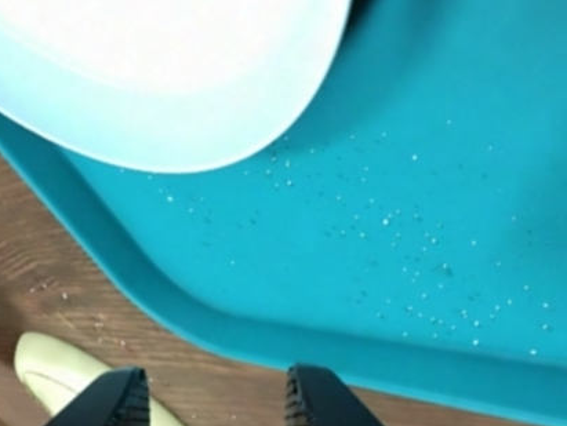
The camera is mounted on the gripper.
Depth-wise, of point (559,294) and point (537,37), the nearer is point (537,37).
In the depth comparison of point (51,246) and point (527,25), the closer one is point (527,25).
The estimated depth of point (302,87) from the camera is 6.2in.
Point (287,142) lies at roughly 8.1in from the camera.
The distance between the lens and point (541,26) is 5.6in.
